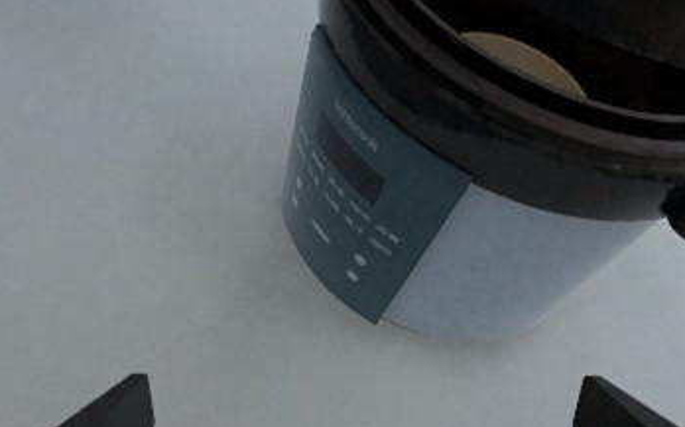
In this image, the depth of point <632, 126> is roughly 218 millimetres.
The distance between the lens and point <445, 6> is 405 millimetres.
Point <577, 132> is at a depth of 213 millimetres.
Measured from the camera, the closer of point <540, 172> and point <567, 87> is point <540, 172>.
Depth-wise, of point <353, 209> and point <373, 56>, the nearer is point <373, 56>.
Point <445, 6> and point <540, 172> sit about 231 millimetres from each other.
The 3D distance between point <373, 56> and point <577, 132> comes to 91 millimetres.
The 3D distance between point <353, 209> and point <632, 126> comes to 141 millimetres.
